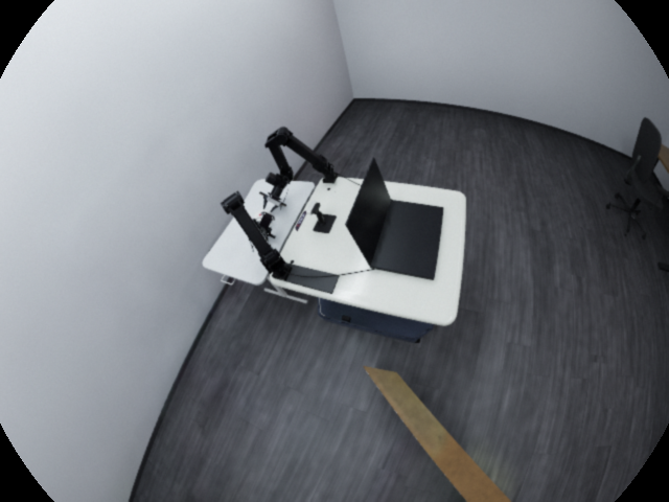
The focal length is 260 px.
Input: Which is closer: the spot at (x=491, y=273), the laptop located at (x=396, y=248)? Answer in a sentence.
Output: Of the spot at (x=491, y=273) and the laptop located at (x=396, y=248), nearest the camera position is the laptop located at (x=396, y=248).
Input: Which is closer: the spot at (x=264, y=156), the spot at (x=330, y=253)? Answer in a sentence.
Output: Of the spot at (x=264, y=156) and the spot at (x=330, y=253), nearest the camera position is the spot at (x=330, y=253).
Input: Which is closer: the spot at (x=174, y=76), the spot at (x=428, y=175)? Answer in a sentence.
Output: Of the spot at (x=174, y=76) and the spot at (x=428, y=175), nearest the camera position is the spot at (x=174, y=76).
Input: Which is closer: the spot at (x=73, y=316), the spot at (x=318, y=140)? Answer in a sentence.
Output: Of the spot at (x=73, y=316) and the spot at (x=318, y=140), nearest the camera position is the spot at (x=73, y=316).
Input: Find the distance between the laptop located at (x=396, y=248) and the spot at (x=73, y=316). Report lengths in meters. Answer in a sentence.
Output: A string stretched from the laptop located at (x=396, y=248) to the spot at (x=73, y=316) would measure 1.71 m.
